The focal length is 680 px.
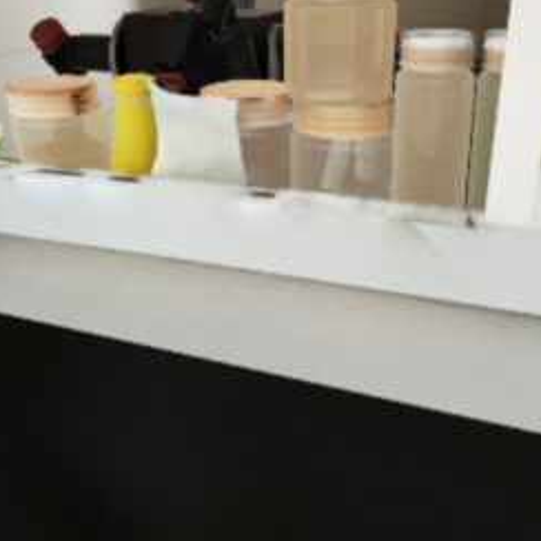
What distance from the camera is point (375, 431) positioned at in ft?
1.021

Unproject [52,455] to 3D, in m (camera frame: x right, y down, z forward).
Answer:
(-0.131, 0.110, 0.411)

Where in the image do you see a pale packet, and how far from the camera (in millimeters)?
(205, 125), 416 millimeters

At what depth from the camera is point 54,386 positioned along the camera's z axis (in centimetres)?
38.4

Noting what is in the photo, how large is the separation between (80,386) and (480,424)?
0.693 feet

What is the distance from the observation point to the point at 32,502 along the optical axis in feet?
1.439

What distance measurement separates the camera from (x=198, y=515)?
382 millimetres

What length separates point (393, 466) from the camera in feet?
1.037

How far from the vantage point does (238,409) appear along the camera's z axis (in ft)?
1.108

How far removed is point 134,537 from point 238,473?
0.335 feet

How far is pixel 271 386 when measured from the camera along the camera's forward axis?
324 millimetres

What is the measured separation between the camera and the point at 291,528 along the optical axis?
359 mm

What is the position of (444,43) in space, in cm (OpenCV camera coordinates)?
(9.0, -11.8, 34.5)
